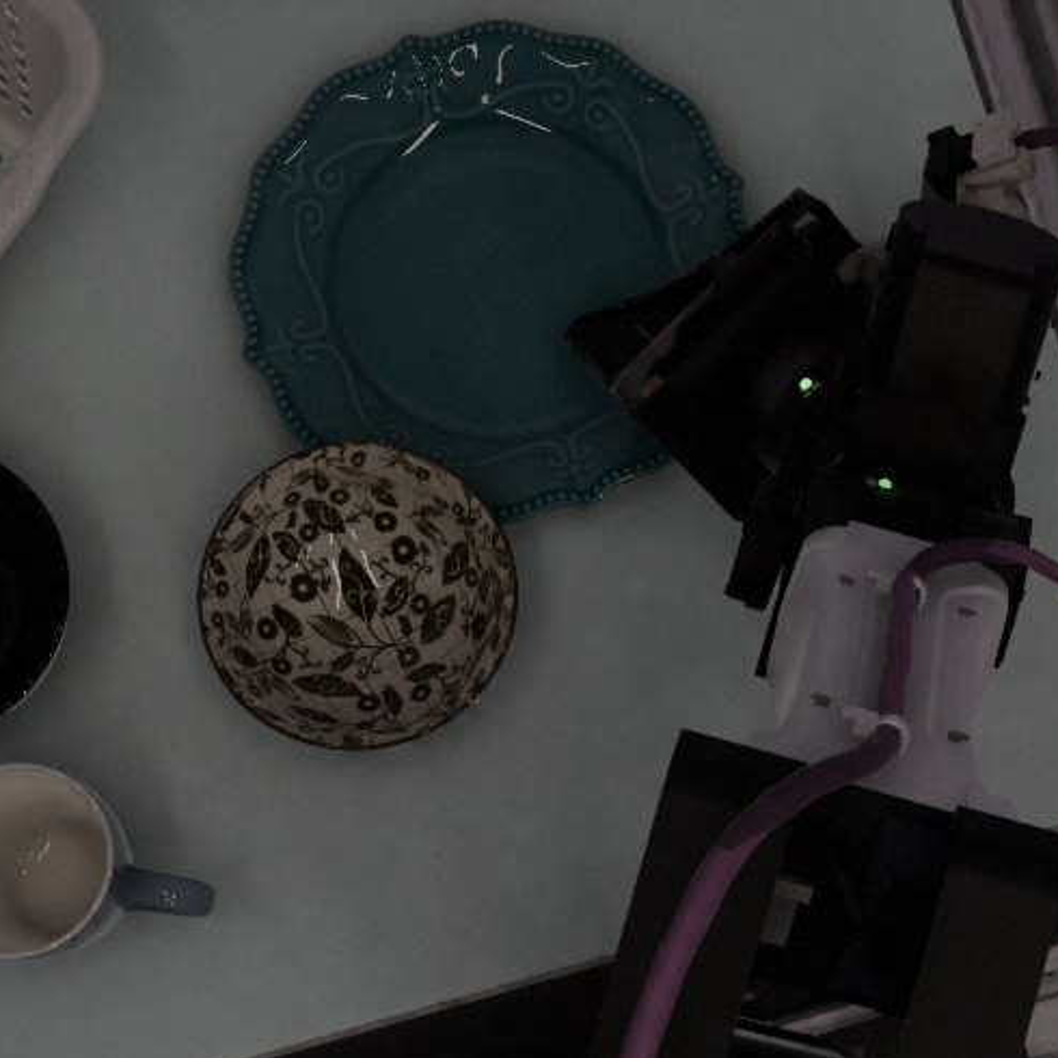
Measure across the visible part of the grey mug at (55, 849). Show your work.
Actual span ≈ 6.8 cm
Endpoints: (32, 762), (81, 947)
Apparent span = √((81 - 32)² + (947 - 762)²) = 191 px
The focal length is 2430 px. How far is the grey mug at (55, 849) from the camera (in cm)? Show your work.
Depth = focal length × actual span / apparent span = 2430 × 6.8 / 191 = 86.5 cm
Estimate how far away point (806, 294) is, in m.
0.860
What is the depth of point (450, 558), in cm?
94.7
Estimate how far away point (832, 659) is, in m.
0.617
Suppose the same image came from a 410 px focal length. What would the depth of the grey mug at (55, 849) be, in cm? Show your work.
Depth = focal length × actual span / apparent span = 410 × 6.8 / 191 = 14.6 cm
